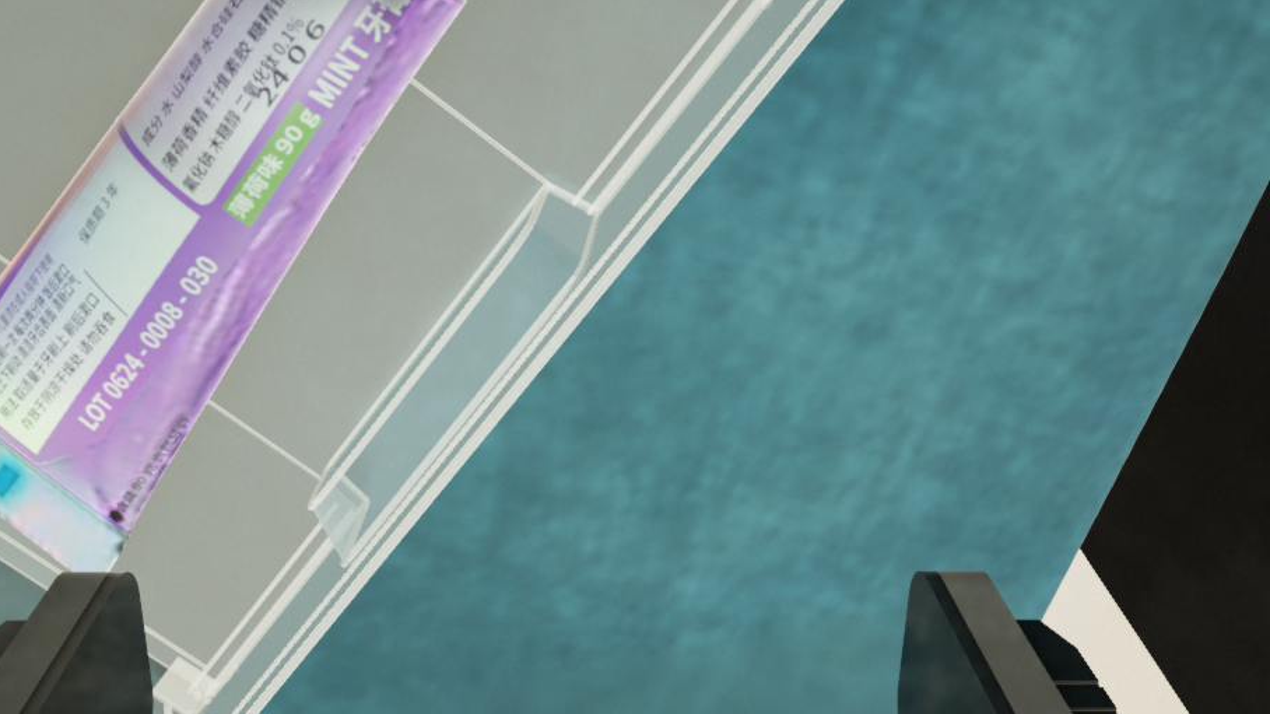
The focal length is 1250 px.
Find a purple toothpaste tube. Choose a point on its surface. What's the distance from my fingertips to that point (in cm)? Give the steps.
Where the fingertips would meet: at (524, 615), depth ≈ 14.2 cm
Purple toothpaste tube: at (182, 178), depth ≈ 19.8 cm
Forward = object depth − fingertip depth = 19.8 − 14.2 = 5.6 cm
Right of the fingertips ≈ -5.6 cm
Down from the fingertips ≈ -5.7 cm
Straight-line distance = √(forward² + right² + down²) = √(5.6² + (-5.6)² + (-5.7)²) = 9.8 cm
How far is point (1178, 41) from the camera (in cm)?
21.5
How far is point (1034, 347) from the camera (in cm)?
23.6
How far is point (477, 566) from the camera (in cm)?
25.9
